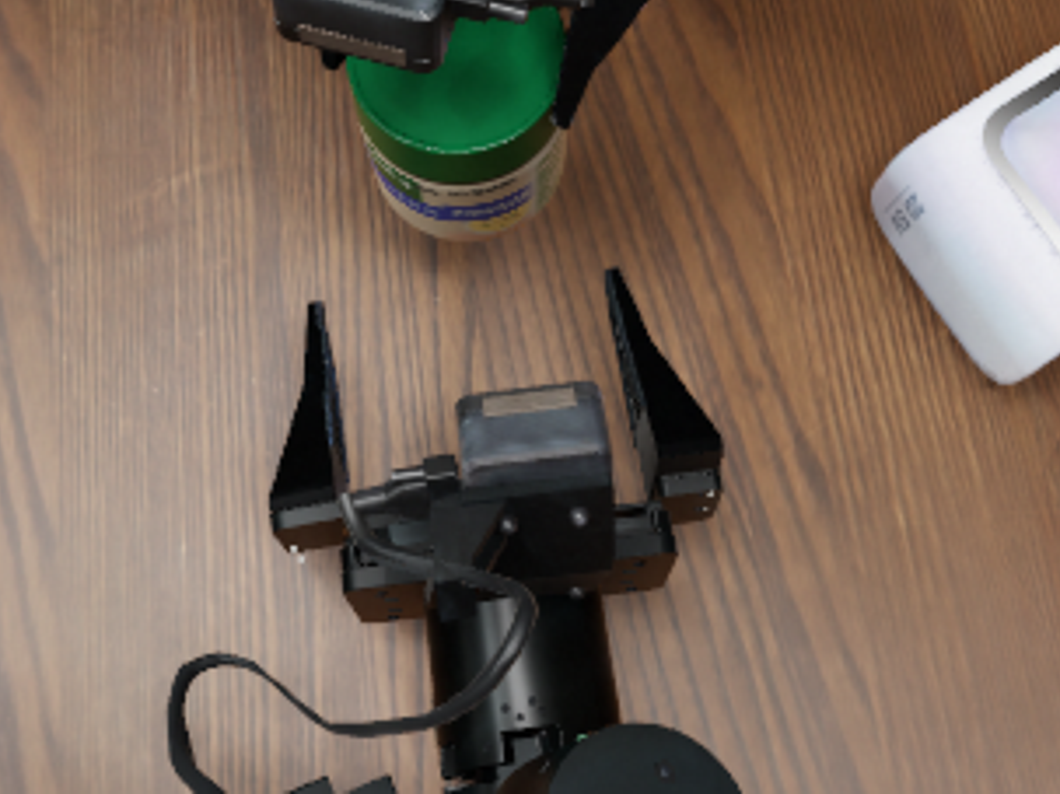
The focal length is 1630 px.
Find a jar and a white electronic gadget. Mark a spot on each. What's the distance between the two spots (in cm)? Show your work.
Jar: at (484, 211), depth ≈ 52.3 cm
White electronic gadget: at (1016, 250), depth ≈ 56.1 cm
Difference across the image ≈ 18.5 cm
Depth difference = 56.1 − 52.3 = 3.8 cm
Total distance = √(difference across the image² + depth difference²) = √(18.5² + 3.8²) = 18.9 cm
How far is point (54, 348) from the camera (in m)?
0.62
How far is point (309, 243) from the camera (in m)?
0.63
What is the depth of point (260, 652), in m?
0.58
